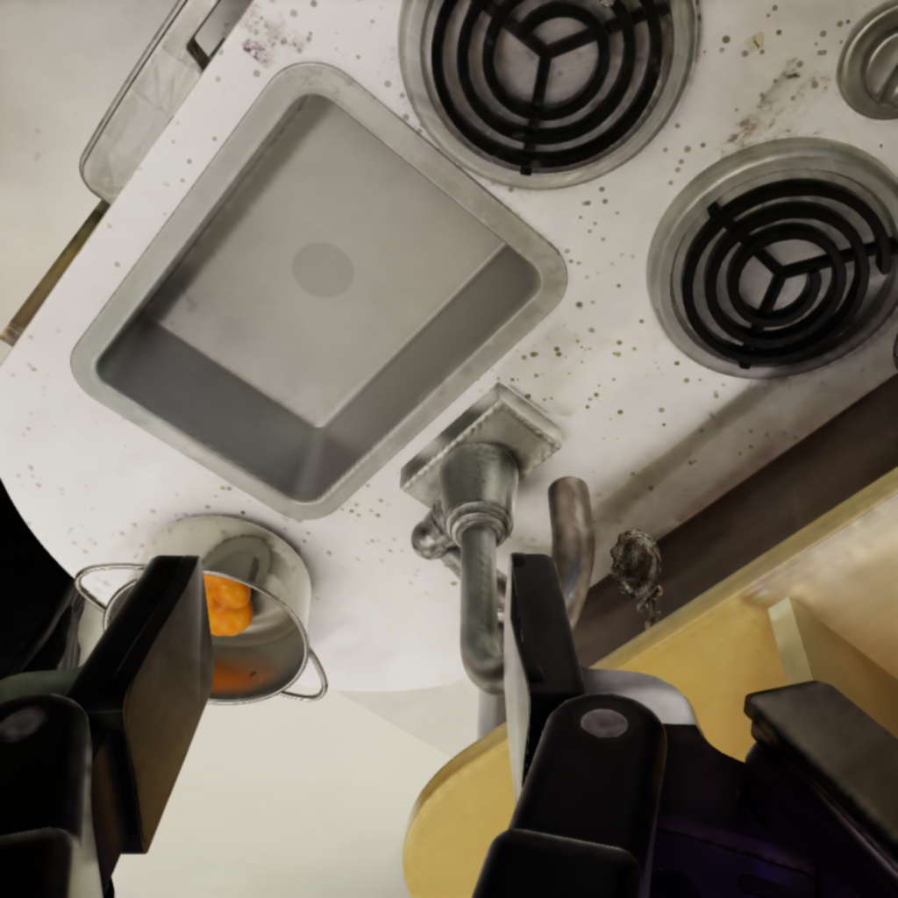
**Question:** Does the tap spout near (484, 582) lie on the left-hand or right-hand side of the gripper?
**Answer:** right

**Question:** As the gripper's camera sees it, which way, up or down, to aim at the point at (695, 651)?
**Answer:** down

**Question:** How much lateral travel brings the tool tip in line with the hanging utensil near (635, 582)? [metres]
**Answer:** right by 0.117 metres

